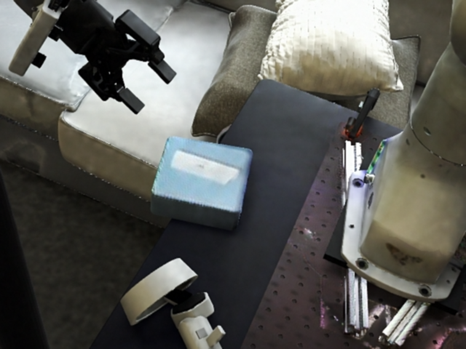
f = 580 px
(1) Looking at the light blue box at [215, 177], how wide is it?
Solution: Around 120 mm across.
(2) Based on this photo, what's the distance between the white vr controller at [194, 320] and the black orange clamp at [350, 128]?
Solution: About 419 mm.
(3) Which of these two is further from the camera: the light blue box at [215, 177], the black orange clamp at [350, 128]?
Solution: That's the black orange clamp.
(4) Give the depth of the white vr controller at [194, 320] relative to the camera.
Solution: That's 642 mm.
